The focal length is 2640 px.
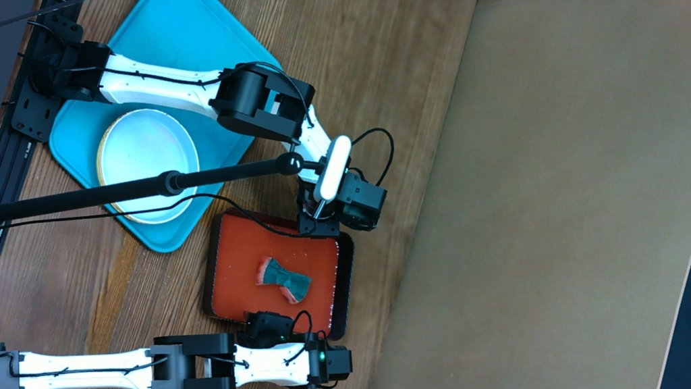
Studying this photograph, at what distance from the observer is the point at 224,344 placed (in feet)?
12.696

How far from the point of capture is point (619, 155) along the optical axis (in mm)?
4166

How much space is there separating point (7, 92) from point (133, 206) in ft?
0.901

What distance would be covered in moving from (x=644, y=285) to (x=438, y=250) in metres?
0.571

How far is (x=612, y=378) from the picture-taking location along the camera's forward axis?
396.5cm

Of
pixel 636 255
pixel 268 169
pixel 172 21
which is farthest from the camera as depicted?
pixel 172 21

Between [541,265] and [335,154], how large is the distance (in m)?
0.949

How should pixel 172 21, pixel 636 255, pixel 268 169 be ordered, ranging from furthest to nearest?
pixel 172 21
pixel 636 255
pixel 268 169

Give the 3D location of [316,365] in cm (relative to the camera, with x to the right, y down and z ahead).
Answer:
(-4.5, 26.1, 404.4)

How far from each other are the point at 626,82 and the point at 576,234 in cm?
26.4

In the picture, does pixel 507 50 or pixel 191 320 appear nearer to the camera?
pixel 191 320

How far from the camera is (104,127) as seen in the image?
4.207 m

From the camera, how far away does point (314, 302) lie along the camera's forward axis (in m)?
4.403

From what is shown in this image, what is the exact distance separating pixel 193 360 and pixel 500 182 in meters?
0.745

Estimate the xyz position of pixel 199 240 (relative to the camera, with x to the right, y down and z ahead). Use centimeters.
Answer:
(-23.8, 7.5, 429.4)

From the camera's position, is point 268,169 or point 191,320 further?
point 191,320

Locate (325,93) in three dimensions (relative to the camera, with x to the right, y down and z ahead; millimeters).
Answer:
(-34, -171, 4470)

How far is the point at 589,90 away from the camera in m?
4.306

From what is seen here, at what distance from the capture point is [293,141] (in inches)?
132.15

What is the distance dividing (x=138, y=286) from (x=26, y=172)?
27.1 centimetres

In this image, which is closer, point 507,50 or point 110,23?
point 110,23

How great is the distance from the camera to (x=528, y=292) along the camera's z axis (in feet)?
13.830

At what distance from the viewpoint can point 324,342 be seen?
406.2cm
